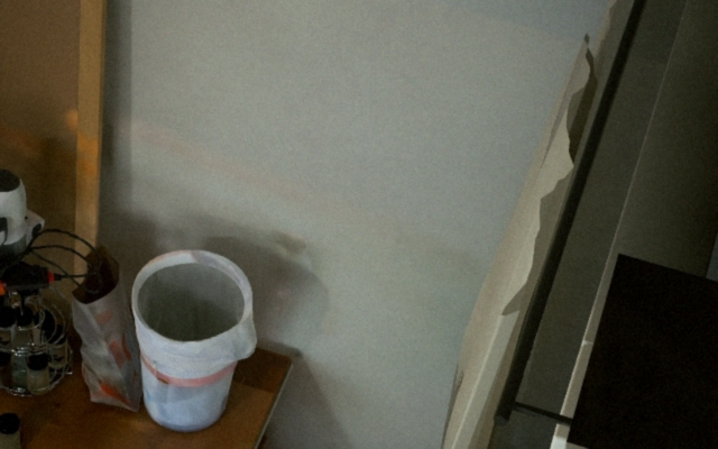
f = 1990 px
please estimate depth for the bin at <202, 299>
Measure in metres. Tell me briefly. Close to 3.94 m.
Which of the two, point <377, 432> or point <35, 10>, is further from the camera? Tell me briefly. Looks like point <377, 432>.
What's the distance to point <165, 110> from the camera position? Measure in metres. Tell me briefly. 3.79 m from the camera.
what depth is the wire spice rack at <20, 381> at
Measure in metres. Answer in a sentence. It's 4.01 m away.
